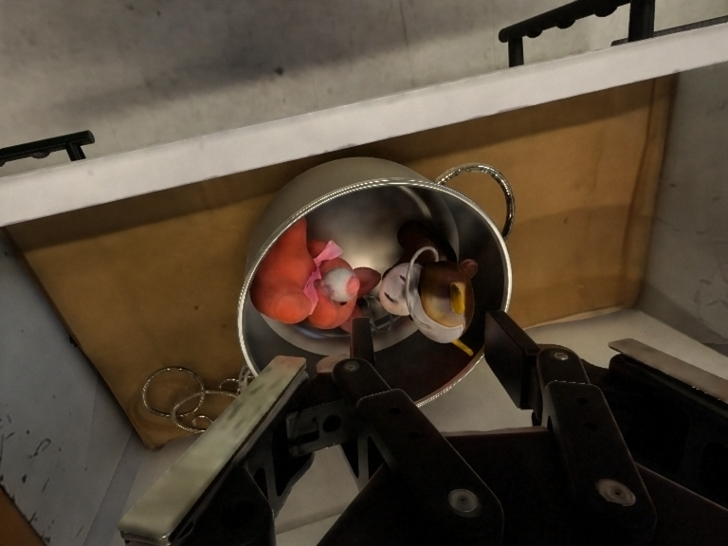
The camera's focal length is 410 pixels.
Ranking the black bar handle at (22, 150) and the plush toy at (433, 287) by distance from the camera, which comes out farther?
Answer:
the black bar handle
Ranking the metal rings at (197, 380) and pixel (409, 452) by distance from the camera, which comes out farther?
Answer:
the metal rings at (197, 380)
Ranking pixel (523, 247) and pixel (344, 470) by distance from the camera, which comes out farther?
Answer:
pixel (523, 247)
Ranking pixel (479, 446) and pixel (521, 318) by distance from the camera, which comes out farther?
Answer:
pixel (521, 318)
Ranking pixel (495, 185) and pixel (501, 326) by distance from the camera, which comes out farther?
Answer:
pixel (495, 185)
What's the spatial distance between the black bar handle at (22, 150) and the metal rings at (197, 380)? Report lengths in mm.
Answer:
385 millimeters
